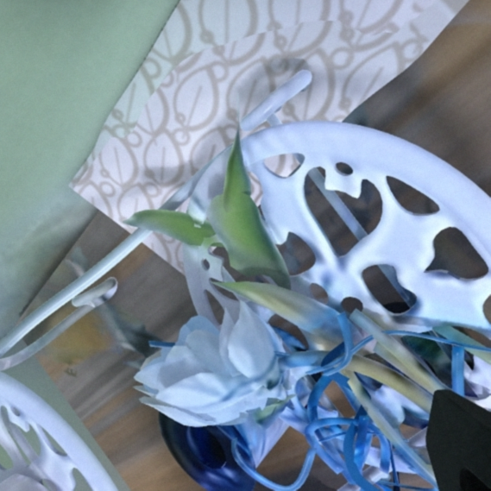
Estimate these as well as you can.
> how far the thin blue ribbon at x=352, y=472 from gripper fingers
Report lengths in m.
0.272 metres.
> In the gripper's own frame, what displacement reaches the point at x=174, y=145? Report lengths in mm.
Left 20 millimetres, down 22 millimetres and forward 282 millimetres.
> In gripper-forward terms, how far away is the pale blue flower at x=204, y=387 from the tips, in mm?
161 millimetres.
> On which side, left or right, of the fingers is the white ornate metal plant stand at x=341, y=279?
Right.
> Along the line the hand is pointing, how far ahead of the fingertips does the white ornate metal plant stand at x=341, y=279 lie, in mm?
180 millimetres.
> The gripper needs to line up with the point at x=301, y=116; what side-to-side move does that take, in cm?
Right 5.8 centimetres.
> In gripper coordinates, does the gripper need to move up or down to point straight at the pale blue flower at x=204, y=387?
Down.
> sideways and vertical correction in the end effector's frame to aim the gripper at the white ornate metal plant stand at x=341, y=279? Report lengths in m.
Right 0.074 metres and down 0.069 metres.
